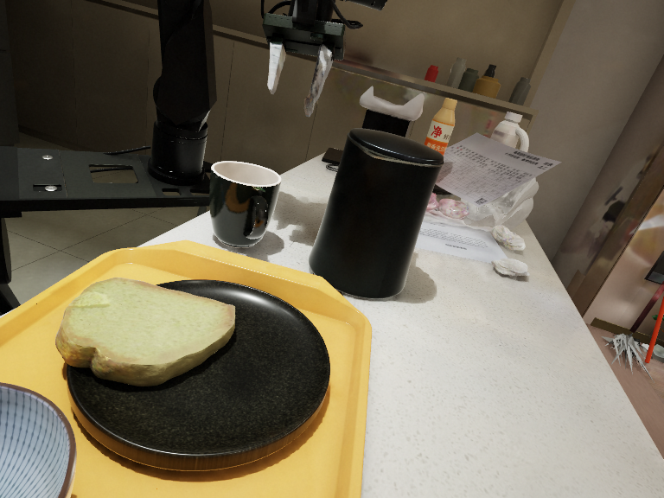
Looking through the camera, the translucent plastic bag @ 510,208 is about 80.9 centimeters away.
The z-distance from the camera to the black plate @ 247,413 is 29.1 centimeters.
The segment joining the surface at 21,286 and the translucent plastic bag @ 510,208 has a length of 181.3 centimeters.
